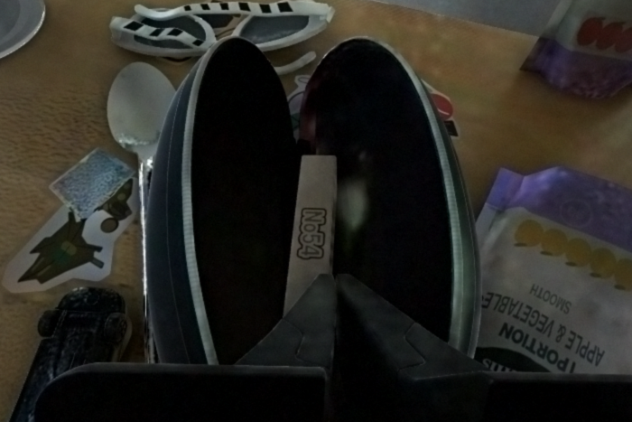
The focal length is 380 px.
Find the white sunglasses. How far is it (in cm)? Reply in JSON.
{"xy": [300, 23], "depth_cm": 22.1}
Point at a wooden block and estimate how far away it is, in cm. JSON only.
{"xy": [310, 252], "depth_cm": 13.5}
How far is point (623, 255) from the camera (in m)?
0.144
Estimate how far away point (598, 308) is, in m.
0.137
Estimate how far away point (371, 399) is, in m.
0.072
